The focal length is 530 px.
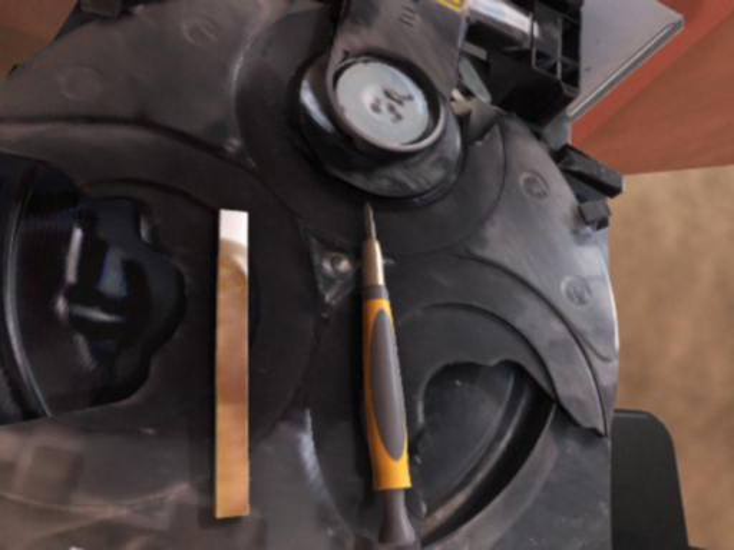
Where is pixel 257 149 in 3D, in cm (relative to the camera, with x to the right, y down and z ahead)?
(-4.1, -4.7, 20.1)

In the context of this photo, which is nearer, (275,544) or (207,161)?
(275,544)

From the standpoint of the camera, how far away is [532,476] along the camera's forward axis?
19.9 centimetres

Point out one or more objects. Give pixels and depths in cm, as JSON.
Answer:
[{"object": "flat narrow strip", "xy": [228, 331], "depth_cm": 16.7}]

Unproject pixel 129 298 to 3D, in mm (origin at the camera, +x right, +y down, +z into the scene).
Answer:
(-78, 8, 176)

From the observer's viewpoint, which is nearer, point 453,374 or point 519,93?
point 453,374

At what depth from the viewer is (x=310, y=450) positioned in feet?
0.55

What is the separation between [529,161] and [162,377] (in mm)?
183

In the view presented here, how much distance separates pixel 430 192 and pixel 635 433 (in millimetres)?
970

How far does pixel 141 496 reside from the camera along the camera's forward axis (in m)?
0.15

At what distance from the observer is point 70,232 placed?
17.7cm

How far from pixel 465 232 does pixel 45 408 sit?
16.0cm

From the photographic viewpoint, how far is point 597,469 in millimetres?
210

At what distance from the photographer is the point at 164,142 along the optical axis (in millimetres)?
188

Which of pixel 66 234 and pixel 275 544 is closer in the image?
pixel 275 544

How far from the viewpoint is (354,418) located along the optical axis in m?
0.18

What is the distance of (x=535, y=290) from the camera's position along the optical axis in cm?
22.2

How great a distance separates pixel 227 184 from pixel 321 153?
0.123ft
